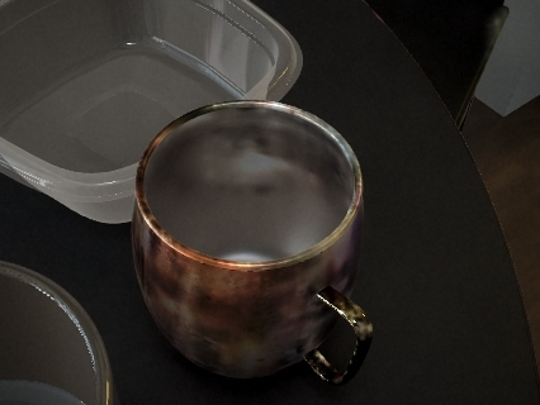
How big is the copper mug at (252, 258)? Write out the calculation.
Physical size ≈ 11.7 cm
Opposite edges: (252, 100), (252, 378)
Size in the image = 378 - 100 = 278 px
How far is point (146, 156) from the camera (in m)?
0.29
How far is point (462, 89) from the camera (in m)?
0.96
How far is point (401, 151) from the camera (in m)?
0.43
